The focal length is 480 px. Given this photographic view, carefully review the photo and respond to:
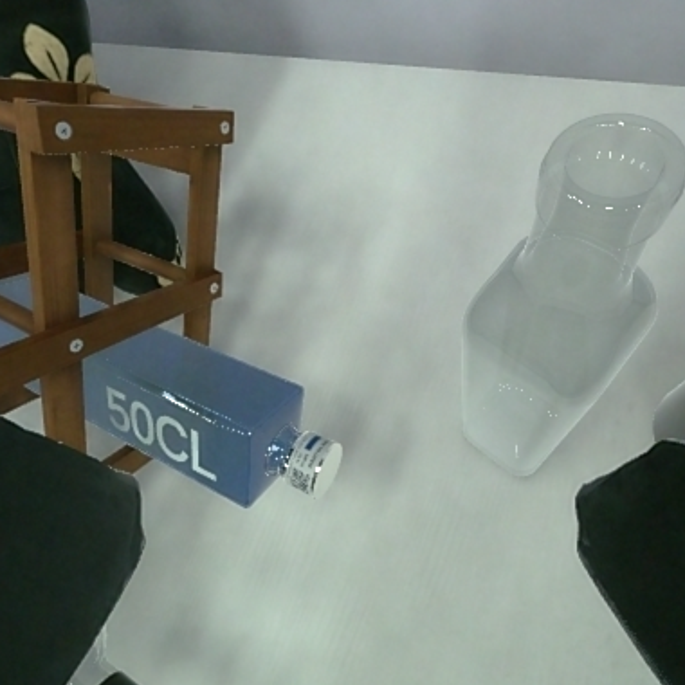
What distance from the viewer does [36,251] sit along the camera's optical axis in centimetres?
22.7

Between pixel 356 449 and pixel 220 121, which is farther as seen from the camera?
pixel 356 449

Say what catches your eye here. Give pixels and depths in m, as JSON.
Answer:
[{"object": "brown wooden wine rack", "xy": [60, 112], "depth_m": 0.204}, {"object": "blue square bottle", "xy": [237, 401], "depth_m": 0.280}, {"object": "clear slim bottle", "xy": [514, 381], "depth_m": 0.173}]

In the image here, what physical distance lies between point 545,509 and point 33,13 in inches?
18.71

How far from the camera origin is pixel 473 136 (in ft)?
1.443

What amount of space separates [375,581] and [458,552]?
2.26 inches

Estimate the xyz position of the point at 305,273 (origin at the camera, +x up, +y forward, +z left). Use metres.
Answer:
(0.062, 0.424, 0.033)

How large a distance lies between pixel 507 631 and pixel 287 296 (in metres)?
0.289

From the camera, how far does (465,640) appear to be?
0.962 ft

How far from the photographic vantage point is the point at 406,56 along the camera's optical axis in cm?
52.2

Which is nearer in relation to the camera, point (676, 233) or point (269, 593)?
point (269, 593)

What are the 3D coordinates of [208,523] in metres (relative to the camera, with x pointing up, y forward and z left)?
(-0.133, 0.358, 0.099)

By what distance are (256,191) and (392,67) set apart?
19.9 cm

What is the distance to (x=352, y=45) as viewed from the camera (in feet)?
1.754

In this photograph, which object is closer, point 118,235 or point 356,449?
point 356,449

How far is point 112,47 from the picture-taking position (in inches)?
25.05

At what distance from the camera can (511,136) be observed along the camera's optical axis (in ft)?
1.410

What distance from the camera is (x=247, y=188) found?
48.0 centimetres
